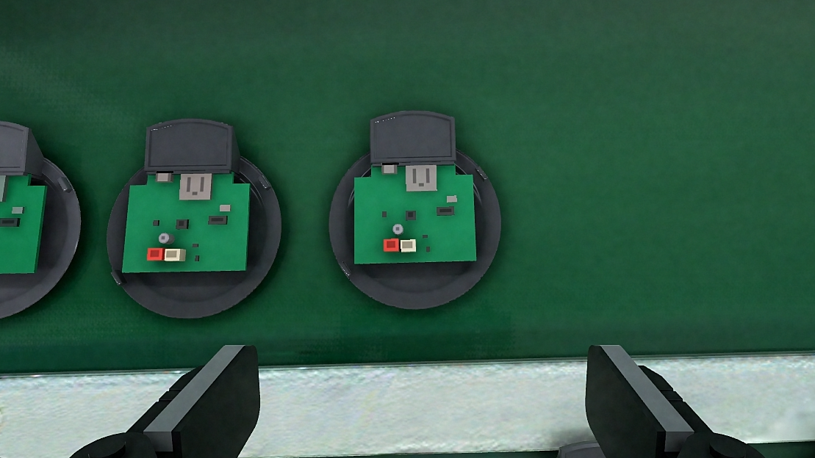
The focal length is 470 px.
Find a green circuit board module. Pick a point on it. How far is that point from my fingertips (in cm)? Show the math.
Where the fingertips would meet: at (422, 367), depth ≈ 12.9 cm
Green circuit board module: at (188, 201), depth ≈ 23.9 cm
Forward = object depth - fingertip depth = 23.9 - 12.9 = 11.0 cm
Right of the fingertips ≈ -12.0 cm
Down from the fingertips ≈ -4.5 cm
Distance = √(forward² + right² + down²) = √(11.0² + (-12.0)² + (-4.5)²) = 16.9 cm
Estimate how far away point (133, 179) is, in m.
0.25
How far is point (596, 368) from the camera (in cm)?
11.6
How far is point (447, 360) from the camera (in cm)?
24.1
